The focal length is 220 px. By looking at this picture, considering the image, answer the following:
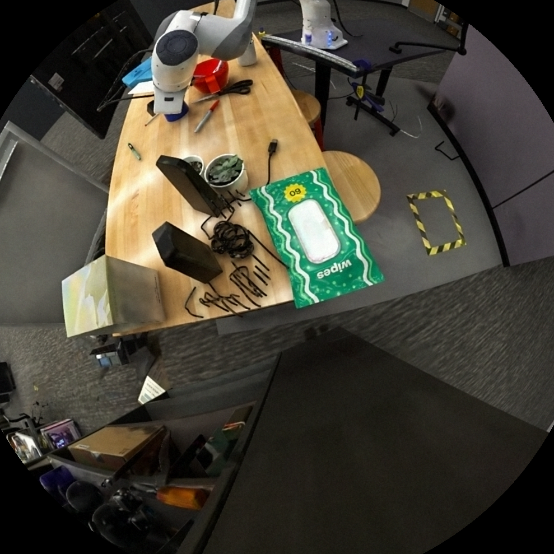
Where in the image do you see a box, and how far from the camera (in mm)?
[96, 292], 266 mm

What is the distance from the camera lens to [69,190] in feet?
3.00

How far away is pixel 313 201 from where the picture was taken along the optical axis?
1.228ft

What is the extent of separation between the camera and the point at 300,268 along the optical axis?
0.36 m

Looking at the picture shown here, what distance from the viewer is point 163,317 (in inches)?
15.82

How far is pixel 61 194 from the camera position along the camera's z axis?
2.851 ft

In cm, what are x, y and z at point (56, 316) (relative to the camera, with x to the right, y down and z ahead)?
(-172.6, 31.7, 106.3)

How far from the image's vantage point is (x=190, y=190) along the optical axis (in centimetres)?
33.0

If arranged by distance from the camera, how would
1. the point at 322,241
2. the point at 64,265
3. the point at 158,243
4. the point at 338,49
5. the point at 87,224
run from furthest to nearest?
the point at 87,224, the point at 64,265, the point at 338,49, the point at 322,241, the point at 158,243

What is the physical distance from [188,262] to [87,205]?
1602mm

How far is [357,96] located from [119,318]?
1.01 meters

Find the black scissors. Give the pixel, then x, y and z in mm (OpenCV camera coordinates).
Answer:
(229, 90), at (-140, -555, 470)

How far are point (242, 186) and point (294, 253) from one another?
6.90 inches

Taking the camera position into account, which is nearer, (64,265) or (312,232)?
(312,232)

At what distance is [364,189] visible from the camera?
0.73 meters

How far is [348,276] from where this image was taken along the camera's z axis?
0.35 metres

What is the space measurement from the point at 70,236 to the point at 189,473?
1.65m

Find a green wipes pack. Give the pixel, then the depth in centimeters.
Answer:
(343, 255), 34.2 centimeters

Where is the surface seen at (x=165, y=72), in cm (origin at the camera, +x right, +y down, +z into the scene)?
(-18.4, -33.7, 21.1)
